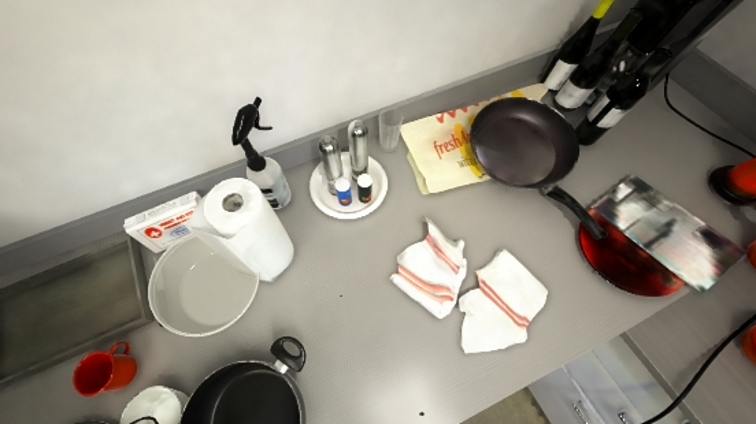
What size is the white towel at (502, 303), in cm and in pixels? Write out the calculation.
True size ≈ 25.9 cm
Endpoints: (461, 346), (531, 274)
Apparent size = sqrt((531 - 461)^2 + (346 - 274)^2) = 100 px
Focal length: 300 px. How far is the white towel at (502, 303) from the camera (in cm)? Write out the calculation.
Depth = focal length * true size / apparent size = 300 * 25.9 / 100 = 77.7 cm
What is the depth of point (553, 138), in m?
0.933
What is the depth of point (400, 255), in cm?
81.1
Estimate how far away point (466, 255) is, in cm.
81.6
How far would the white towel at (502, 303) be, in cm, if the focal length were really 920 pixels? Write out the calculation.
Depth = focal length * true size / apparent size = 920 * 25.9 / 100 = 238.3 cm
